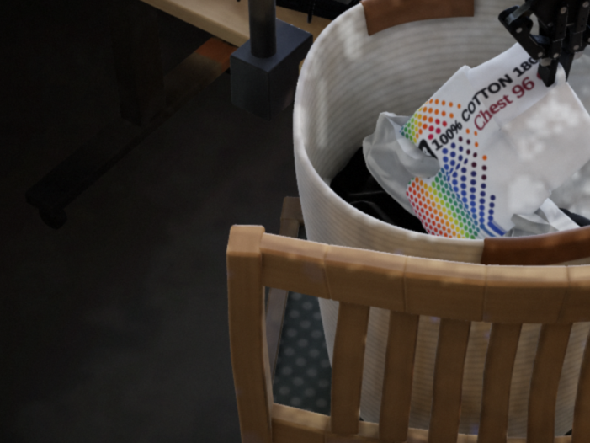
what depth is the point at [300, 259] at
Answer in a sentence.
It's about 1.43 meters away.

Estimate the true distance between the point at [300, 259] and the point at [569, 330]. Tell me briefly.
Roughly 0.25 meters in a straight line.

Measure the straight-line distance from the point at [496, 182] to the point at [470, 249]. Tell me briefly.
Close to 0.13 meters.

